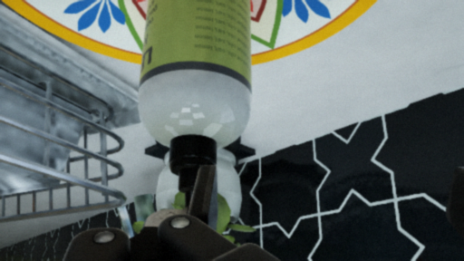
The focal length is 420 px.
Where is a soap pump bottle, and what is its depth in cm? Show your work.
Location: (214, 93)
Endpoints: (140, 74), (251, 74)
Apparent size = 251 - 140 = 111 px
Actual size: about 6.4 cm
Depth = focal length * actual size / apparent size = 420 * 6.4 / 111 = 24.2 cm
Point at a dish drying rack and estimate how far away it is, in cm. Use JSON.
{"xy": [82, 84], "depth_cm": 44.1}
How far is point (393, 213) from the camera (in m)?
0.471
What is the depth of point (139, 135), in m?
0.583
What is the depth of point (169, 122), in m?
0.229
